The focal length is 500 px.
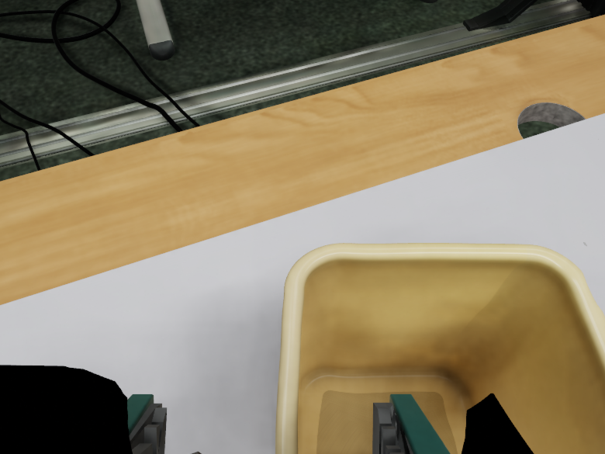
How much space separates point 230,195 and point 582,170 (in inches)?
8.07

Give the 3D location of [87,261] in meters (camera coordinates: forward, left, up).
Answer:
(0.279, 0.120, -0.019)

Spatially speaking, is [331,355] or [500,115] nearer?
[331,355]

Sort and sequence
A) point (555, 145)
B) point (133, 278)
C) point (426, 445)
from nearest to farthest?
point (426, 445) < point (133, 278) < point (555, 145)

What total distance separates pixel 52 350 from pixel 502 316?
0.643ft

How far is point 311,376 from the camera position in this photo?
0.718ft

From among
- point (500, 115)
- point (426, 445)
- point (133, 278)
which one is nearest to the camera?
point (426, 445)

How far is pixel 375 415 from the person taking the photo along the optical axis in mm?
90

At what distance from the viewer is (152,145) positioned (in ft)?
1.063

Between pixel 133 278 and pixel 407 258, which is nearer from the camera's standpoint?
pixel 407 258

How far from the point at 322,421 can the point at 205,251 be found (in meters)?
0.104

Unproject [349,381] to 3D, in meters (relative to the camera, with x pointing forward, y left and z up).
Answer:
(0.219, -0.021, -0.068)

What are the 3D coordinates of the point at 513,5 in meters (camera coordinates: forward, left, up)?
(1.248, -0.517, 0.543)

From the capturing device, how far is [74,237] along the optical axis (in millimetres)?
287

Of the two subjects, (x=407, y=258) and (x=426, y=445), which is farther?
(x=407, y=258)

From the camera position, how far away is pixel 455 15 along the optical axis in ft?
4.518

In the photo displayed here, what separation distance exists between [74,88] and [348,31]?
706 mm

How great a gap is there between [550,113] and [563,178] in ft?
0.291

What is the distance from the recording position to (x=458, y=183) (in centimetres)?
28.6

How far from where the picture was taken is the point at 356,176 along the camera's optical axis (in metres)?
0.313

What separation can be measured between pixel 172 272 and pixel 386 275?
0.141 metres

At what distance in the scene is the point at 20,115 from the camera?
1124 millimetres

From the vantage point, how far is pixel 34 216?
29.4 centimetres
